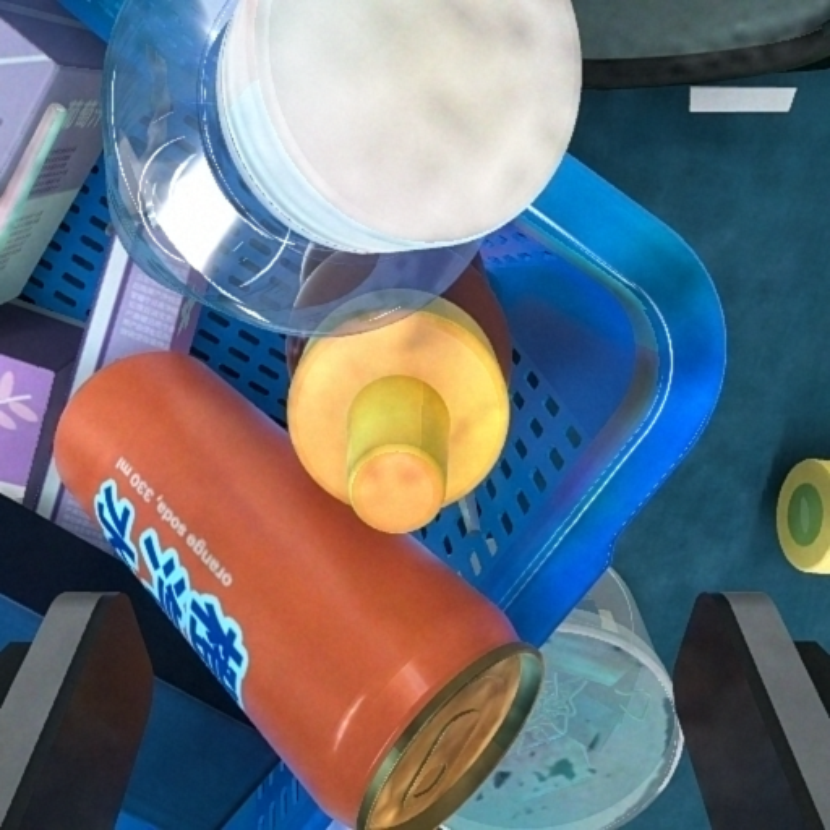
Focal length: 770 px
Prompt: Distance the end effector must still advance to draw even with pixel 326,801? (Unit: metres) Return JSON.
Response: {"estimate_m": 0.015}

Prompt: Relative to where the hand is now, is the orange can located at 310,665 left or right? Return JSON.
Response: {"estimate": "left"}

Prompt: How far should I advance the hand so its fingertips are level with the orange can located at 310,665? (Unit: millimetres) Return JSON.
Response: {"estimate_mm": 32}

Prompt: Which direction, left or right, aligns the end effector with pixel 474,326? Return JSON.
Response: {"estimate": "right"}

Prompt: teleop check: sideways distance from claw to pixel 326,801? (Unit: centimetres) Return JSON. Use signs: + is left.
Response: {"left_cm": 1.7}

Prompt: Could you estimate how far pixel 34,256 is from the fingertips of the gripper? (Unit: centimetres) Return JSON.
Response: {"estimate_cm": 21.5}

